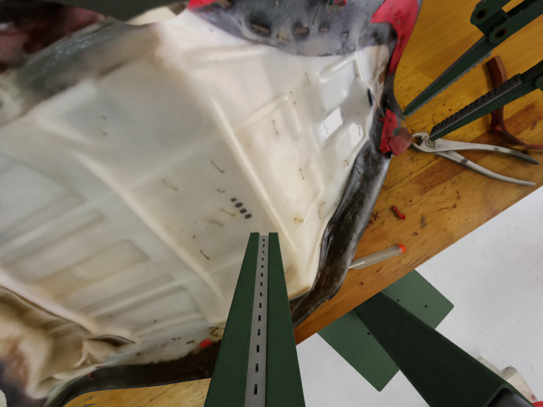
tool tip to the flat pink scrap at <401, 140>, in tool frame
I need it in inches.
right: 6.3 inches; up: 1.1 inches; forward: 6.2 inches

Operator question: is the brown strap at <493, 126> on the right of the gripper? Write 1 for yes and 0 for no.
1

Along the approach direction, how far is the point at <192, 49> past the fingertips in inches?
0.7 inches

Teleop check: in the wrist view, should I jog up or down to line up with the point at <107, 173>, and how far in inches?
up: 1.6 inches

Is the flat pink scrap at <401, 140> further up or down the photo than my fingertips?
up

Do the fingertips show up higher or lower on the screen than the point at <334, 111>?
lower

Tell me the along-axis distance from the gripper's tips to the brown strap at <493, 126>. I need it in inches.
8.5 inches

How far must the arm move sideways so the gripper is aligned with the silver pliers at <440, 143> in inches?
right: 9.7 inches

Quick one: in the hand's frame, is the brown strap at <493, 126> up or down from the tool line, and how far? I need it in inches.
up: 1.5 inches

